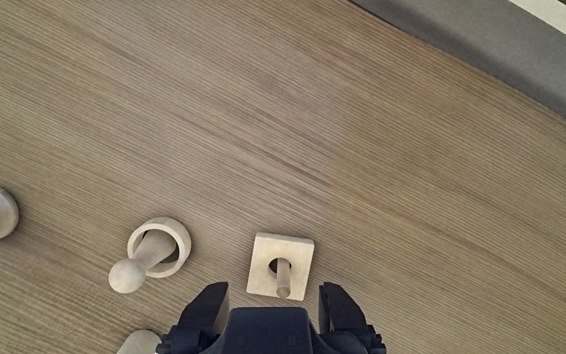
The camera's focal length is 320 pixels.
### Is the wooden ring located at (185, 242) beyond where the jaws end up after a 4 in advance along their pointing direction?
no

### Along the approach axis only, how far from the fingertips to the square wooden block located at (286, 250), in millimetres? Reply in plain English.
Moving straight along its axis, the tool tip reaches the level of the square wooden block located at (286, 250) after 47 mm.

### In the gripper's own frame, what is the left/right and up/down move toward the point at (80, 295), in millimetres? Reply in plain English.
The alignment correction needed for the point at (80, 295) in the end effector's frame is 153 mm left and 34 mm down.

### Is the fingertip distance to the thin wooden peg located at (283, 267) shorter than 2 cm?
no

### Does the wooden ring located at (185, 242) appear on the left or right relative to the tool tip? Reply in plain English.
The wooden ring located at (185, 242) is positioned to the gripper's left.

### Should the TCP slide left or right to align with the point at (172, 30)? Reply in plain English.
The point at (172, 30) is positioned to the gripper's left.

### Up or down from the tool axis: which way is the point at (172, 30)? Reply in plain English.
To aim directly at the point at (172, 30), the end effector must shift, in its own frame, up.

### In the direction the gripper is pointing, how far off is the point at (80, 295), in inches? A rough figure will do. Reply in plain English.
Along the tool axis, the point at (80, 295) sits beyond the tool tip by 2 in.

